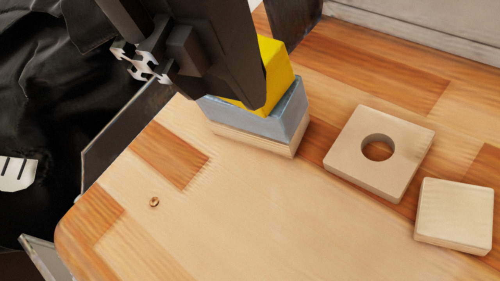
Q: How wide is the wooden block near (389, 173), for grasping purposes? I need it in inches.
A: About 1.8 in
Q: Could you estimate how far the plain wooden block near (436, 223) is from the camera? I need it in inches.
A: About 6.4 in
